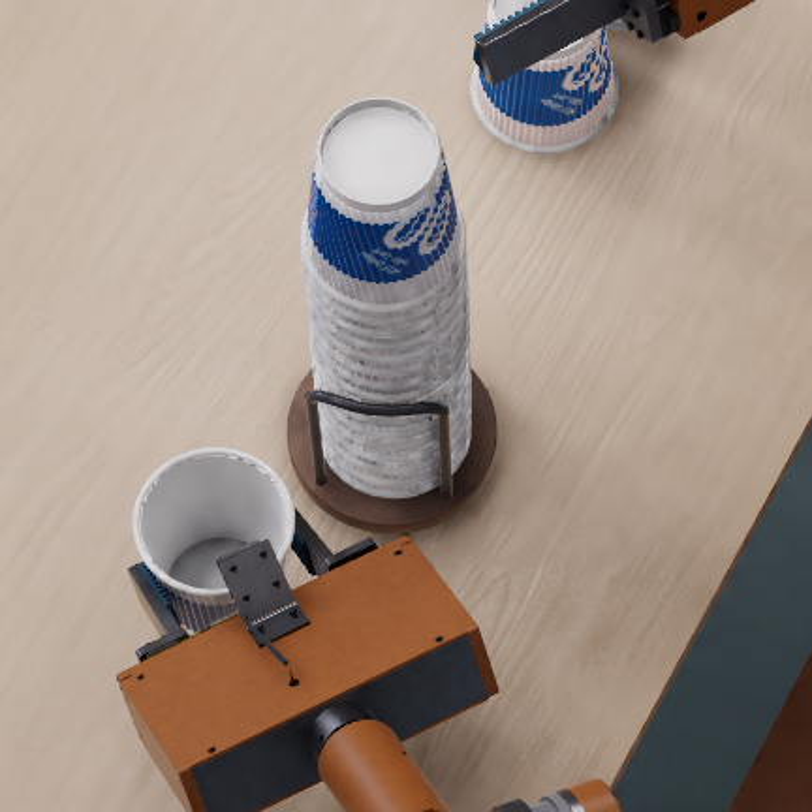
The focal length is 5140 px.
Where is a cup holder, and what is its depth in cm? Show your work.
Location: (476, 468)
Edge pixels: (289, 451), (495, 449)
Apparent size = sqrt((495 - 289)**2 + (451 - 449)**2) = 206 px
Actual size ~ 10.6 cm
Depth = focal length * actual size / apparent size = 5140 * 10.6 / 206 = 264.5 cm
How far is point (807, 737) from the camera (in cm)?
297.3
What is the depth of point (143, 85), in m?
2.751
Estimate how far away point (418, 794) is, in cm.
235.2
